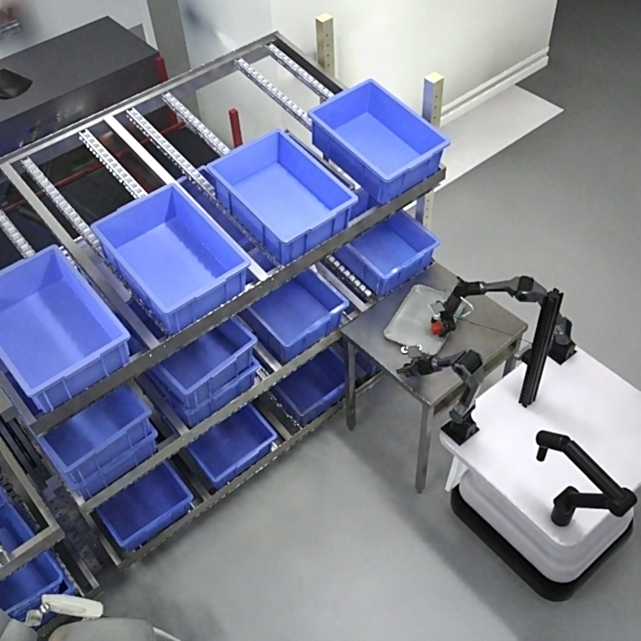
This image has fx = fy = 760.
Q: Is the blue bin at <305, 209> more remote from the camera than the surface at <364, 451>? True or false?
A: false
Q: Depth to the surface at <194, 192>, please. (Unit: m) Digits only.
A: 3.67
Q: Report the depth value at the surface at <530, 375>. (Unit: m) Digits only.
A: 2.89
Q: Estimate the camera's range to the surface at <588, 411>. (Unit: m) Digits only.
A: 3.01
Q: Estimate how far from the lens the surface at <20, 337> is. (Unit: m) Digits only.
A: 2.60
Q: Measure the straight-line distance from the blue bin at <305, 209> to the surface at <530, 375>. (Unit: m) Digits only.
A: 1.08
